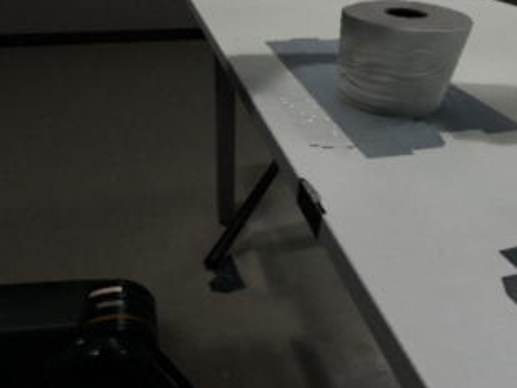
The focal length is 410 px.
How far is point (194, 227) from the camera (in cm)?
137.7
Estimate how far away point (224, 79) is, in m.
1.096
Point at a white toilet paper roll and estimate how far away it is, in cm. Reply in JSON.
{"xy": [382, 75], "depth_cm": 43.2}
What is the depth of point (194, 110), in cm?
211.2
